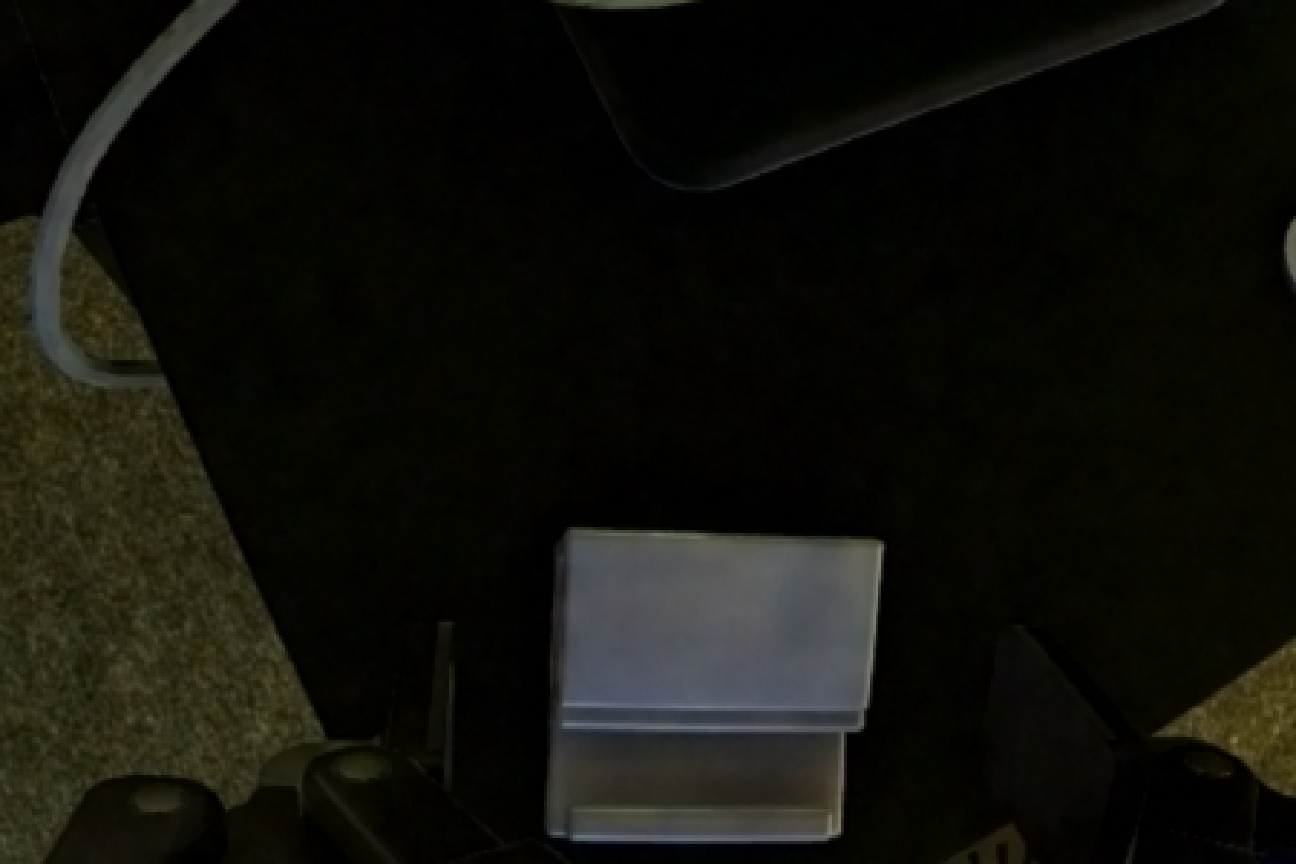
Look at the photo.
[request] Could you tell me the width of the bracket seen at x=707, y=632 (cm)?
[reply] The bracket seen at x=707, y=632: about 4.4cm.
